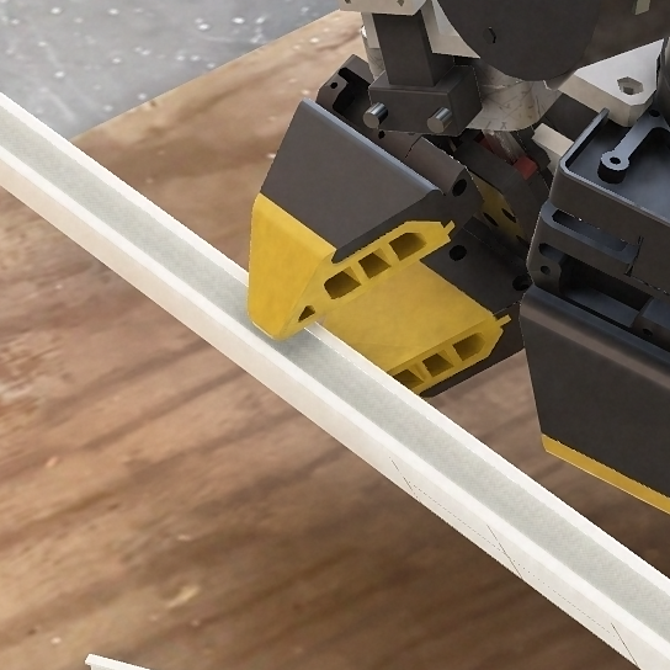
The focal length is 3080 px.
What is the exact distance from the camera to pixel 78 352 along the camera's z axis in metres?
1.05

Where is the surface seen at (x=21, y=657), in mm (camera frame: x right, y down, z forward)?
(-97, 100, 955)

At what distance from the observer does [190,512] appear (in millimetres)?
995

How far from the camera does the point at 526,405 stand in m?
1.02

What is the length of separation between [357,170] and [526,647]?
156 millimetres

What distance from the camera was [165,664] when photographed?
95.0 centimetres

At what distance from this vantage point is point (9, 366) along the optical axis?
1.05 m

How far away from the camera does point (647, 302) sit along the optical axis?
2.182ft

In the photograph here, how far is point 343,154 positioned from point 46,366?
16.9cm

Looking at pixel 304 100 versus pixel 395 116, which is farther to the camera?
pixel 304 100

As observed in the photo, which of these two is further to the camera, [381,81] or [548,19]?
[381,81]

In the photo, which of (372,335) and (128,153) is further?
(128,153)

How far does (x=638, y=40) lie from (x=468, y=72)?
12.4cm

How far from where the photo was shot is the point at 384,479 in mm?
1001

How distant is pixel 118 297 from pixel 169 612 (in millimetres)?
148

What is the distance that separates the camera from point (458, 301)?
3.201 feet

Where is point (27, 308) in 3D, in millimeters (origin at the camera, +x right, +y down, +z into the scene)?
(-106, -9, 1070)
